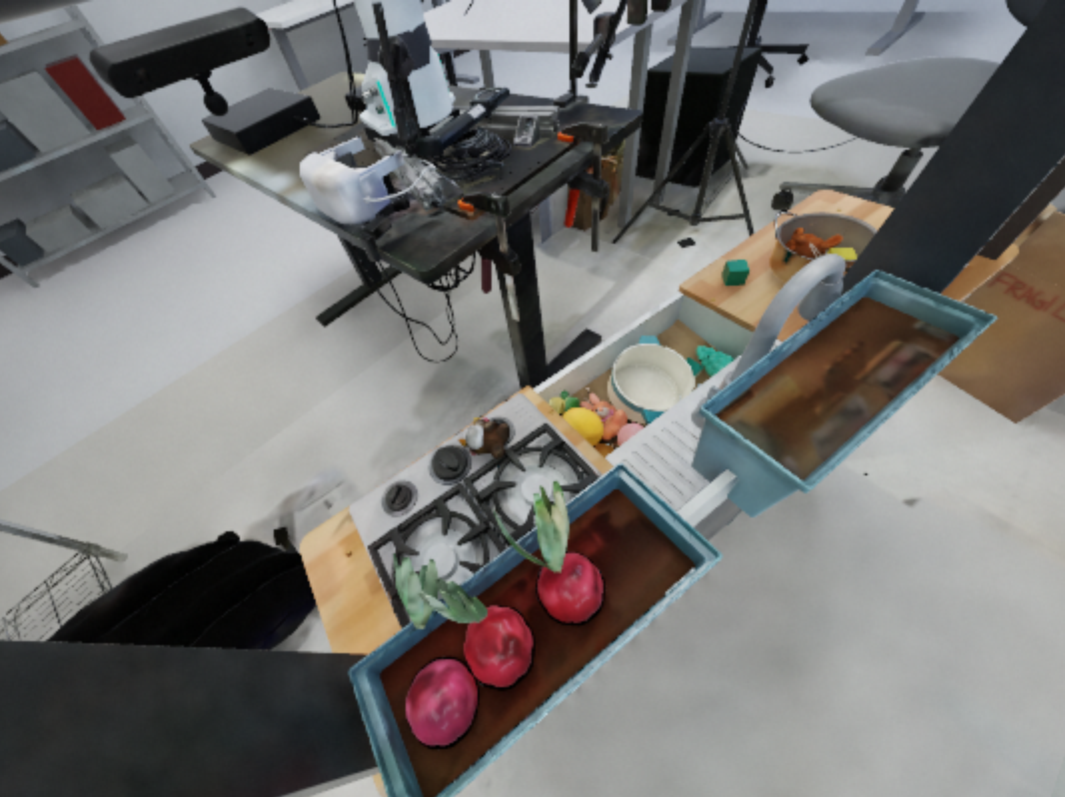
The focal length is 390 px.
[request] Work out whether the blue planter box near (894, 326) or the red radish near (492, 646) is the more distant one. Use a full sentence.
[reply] Between the blue planter box near (894, 326) and the red radish near (492, 646), the more distant from the lens is the blue planter box.
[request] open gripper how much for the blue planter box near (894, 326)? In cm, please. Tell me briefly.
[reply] The blue planter box near (894, 326) is roughly 11.0 centimetres across.
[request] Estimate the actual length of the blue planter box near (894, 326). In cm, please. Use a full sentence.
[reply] Lengthwise, the blue planter box near (894, 326) comes in at around 26.8 centimetres.
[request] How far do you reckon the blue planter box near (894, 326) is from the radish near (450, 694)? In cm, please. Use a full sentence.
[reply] distance from the blue planter box near (894, 326) to the radish near (450, 694) is roughly 51.9 centimetres
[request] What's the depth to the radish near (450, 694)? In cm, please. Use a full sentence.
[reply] The distance from the camera to the radish near (450, 694) is 26.1 centimetres.
